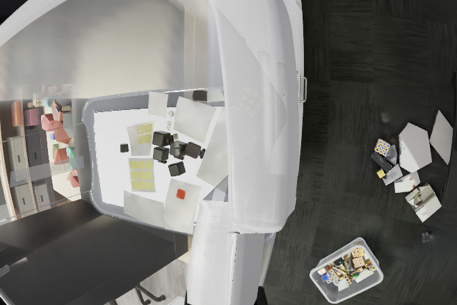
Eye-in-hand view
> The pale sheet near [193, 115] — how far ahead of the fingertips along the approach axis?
Around 0.275 m
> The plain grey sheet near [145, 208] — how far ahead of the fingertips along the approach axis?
Around 0.315 m
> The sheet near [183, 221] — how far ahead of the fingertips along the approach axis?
Around 0.282 m
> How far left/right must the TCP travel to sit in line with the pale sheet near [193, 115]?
0.033 m to the left
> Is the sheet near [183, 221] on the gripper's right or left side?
Left
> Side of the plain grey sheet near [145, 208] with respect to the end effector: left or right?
Left
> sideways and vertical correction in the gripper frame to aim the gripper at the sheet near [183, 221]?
0.054 m to the left / 0.084 m down
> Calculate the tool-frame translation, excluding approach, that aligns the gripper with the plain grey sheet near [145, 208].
0.127 m to the left / 0.075 m down
